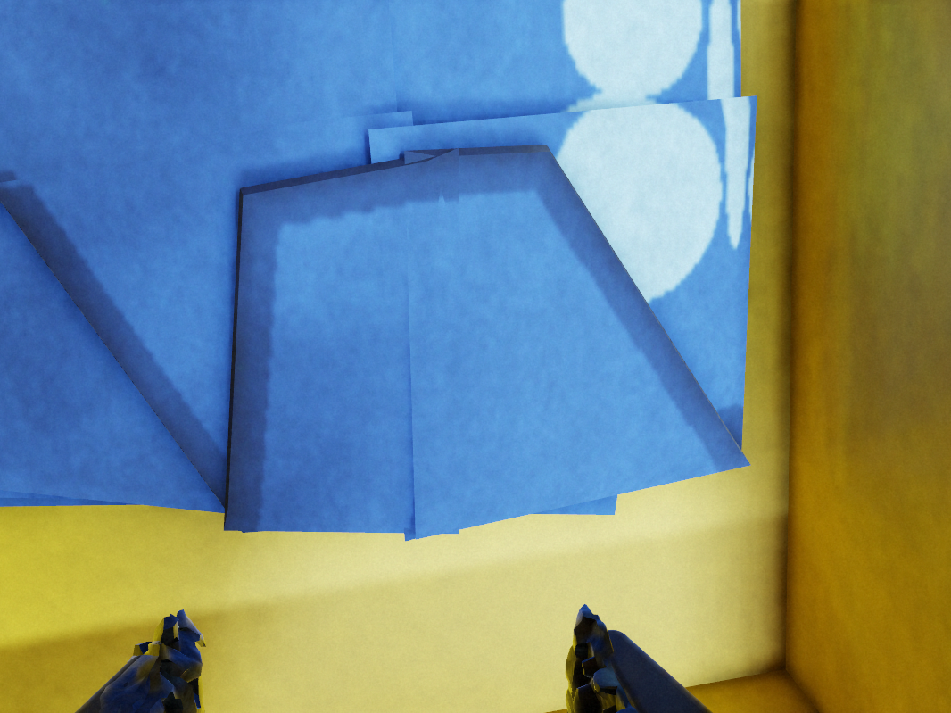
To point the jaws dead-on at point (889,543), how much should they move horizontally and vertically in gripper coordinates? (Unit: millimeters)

The alignment correction needed for point (889,543) in the tool frame is 109 mm to the right and 44 mm down.

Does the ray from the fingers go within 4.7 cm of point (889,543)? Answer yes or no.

no

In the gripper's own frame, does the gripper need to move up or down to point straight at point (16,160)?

Move the gripper up.

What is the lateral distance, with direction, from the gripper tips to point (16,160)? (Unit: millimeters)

Close to 69 mm to the left.

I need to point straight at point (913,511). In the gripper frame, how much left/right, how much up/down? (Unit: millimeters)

Shift 109 mm to the right and 32 mm down.

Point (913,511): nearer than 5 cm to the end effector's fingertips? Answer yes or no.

no

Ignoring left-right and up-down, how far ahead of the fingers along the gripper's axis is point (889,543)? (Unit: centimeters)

Estimated 8.0 cm.

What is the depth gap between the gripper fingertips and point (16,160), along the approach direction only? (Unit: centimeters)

9.6 cm or so.

